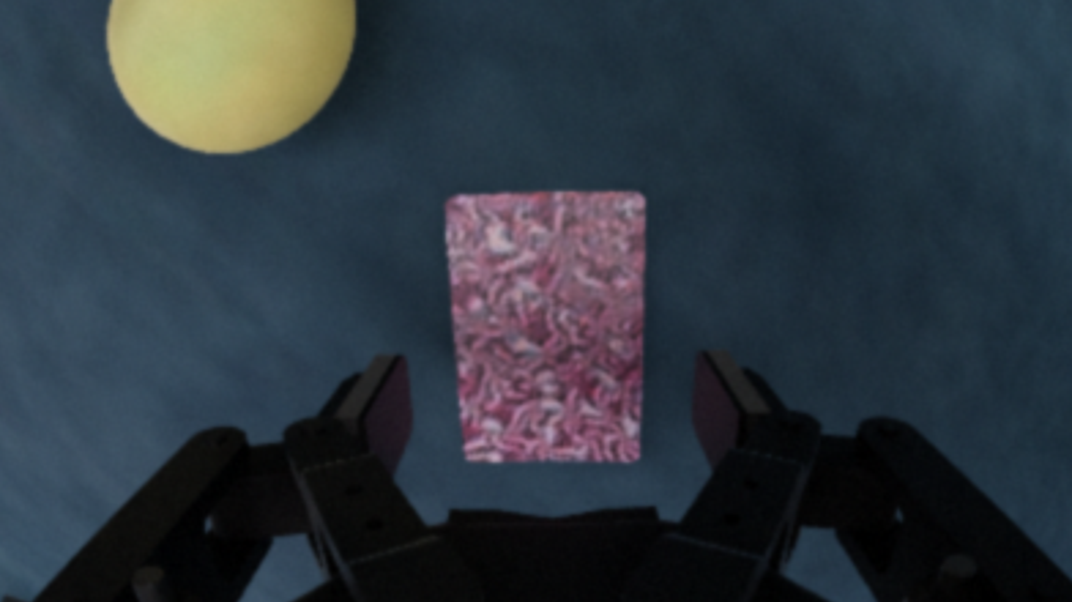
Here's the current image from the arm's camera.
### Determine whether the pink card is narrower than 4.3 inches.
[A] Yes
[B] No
[A]

